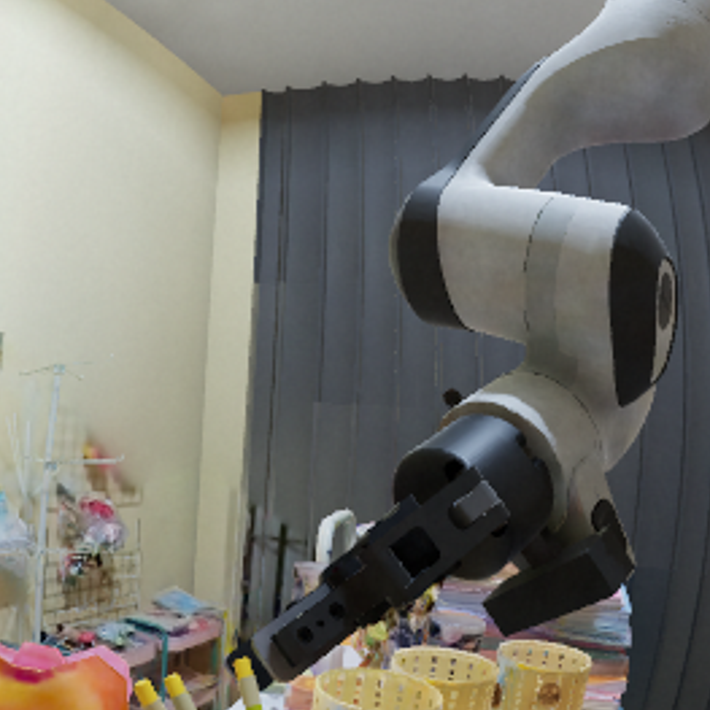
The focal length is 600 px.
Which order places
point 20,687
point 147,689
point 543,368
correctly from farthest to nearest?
point 543,368 → point 147,689 → point 20,687

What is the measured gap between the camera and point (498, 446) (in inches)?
11.16

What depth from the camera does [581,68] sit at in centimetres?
39.7

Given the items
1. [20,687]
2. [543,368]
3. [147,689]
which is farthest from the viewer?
[543,368]

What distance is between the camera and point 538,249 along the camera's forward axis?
1.049 feet

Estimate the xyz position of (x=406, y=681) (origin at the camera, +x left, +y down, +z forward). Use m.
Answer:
(-0.044, 0.218, 0.370)

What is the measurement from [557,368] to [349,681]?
0.818 feet

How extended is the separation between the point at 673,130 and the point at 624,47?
0.239 feet

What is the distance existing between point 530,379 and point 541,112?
0.21 m

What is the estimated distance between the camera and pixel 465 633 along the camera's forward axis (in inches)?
17.83

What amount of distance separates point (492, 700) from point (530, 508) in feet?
0.69

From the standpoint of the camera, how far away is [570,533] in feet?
0.97

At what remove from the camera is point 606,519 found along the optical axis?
0.968 ft

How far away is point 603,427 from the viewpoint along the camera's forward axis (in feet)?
1.07

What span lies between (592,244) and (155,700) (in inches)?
11.52

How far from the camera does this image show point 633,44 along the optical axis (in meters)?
0.37

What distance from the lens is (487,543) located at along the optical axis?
271 millimetres

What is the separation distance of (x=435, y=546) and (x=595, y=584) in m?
0.11

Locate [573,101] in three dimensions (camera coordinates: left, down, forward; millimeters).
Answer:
(-167, -194, 411)

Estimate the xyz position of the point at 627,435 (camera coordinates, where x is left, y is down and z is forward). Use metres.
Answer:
(-0.170, 0.038, 0.350)

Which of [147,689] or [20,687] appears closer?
[20,687]

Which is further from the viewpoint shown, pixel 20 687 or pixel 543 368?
pixel 543 368
